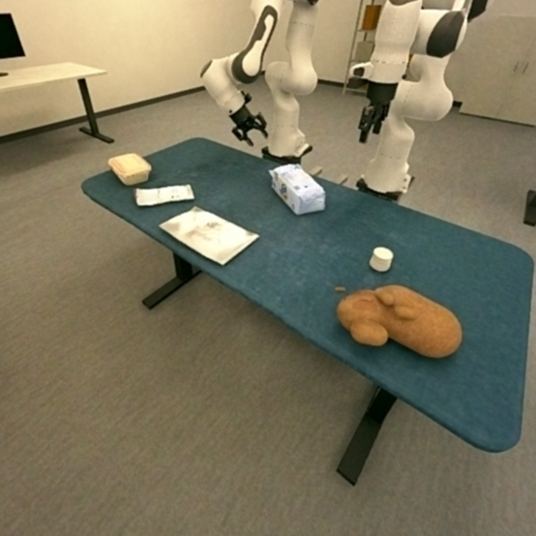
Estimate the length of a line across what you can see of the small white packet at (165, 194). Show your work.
Real size: about 21.6 cm
Opposite edges: (134, 197), (192, 193)
Size in pixels = sqrt((192 - 134)^2 + (197 - 193)^2) = 58 px
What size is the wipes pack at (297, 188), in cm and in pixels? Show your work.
Real size: about 23.7 cm
Opposite edges: (277, 168), (319, 210)
Size in pixels = sqrt((319 - 277)^2 + (210 - 168)^2) = 59 px
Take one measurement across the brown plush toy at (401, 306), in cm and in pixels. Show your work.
Real size: about 11.8 cm
Opposite edges: (395, 340), (406, 287)
Size in pixels = sqrt((406 - 395)^2 + (340 - 287)^2) = 54 px
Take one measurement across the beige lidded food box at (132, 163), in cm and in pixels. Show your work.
Real size: about 13.6 cm
Opposite edges: (113, 168), (144, 161)
Size in pixels = sqrt((144 - 113)^2 + (168 - 161)^2) = 32 px
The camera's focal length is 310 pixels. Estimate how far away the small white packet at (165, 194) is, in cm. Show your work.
Distance = focal length * real size / size in pixels = 310 * 21.6 / 58 = 115.4 cm
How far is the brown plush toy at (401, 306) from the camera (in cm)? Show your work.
Distance = focal length * real size / size in pixels = 310 * 11.8 / 54 = 67.7 cm
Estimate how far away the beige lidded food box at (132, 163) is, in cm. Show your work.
Distance = focal length * real size / size in pixels = 310 * 13.6 / 32 = 131.8 cm
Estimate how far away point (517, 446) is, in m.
1.20
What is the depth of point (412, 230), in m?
1.07
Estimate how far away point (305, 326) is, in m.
0.76
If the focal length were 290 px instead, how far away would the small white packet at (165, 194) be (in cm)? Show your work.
Distance = focal length * real size / size in pixels = 290 * 21.6 / 58 = 108.0 cm
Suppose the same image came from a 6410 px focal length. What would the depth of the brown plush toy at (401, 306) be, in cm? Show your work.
Distance = focal length * real size / size in pixels = 6410 * 11.8 / 54 = 1400.7 cm
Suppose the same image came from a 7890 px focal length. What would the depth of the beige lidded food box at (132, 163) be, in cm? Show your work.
Distance = focal length * real size / size in pixels = 7890 * 13.6 / 32 = 3353.2 cm
